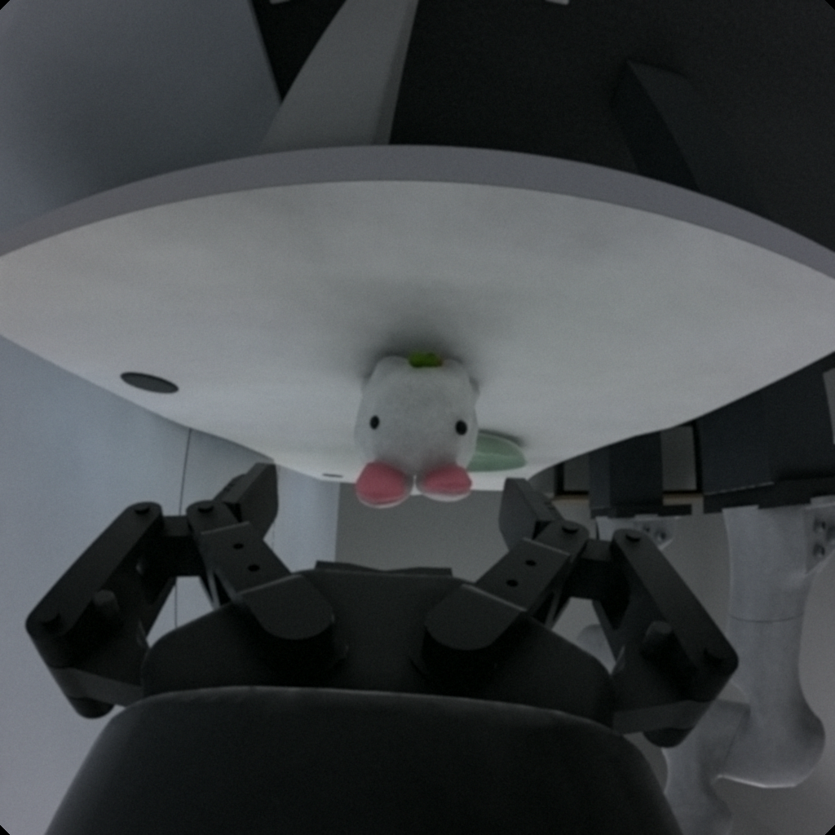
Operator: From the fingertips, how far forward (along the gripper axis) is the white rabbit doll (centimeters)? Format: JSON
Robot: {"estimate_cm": 4.1}
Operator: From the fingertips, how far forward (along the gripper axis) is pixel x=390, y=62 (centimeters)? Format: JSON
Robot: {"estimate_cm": 16.2}
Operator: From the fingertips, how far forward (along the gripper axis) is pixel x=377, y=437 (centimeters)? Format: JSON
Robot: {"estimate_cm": 5.1}
